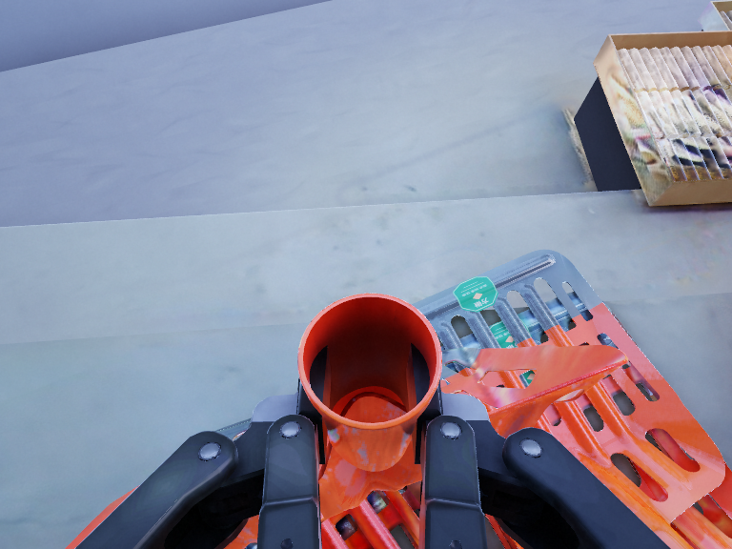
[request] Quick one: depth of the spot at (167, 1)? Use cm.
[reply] Around 152 centimeters.
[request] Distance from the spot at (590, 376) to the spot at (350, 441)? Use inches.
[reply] Around 5 inches.
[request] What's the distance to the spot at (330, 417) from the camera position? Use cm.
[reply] 12 centimeters, roughly.
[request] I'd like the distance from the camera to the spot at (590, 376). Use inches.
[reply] It's about 8 inches away.
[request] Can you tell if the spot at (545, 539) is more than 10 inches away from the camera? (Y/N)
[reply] N.
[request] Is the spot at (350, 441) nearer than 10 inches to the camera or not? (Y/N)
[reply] Y.
